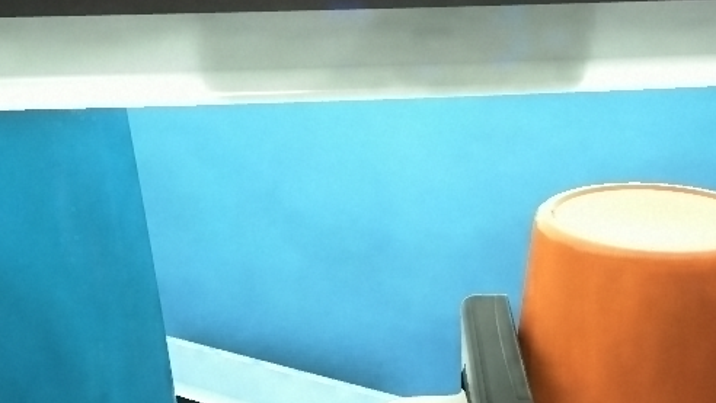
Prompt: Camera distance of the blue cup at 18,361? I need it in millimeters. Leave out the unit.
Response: 144

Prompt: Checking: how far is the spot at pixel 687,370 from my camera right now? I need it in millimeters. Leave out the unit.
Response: 141

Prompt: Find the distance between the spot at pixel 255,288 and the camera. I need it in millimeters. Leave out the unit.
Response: 294

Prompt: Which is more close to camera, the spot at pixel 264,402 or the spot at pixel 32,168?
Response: spot at pixel 32,168

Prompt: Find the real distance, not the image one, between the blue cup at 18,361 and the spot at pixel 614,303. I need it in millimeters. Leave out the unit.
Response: 71

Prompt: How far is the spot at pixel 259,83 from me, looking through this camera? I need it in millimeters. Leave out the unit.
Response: 115

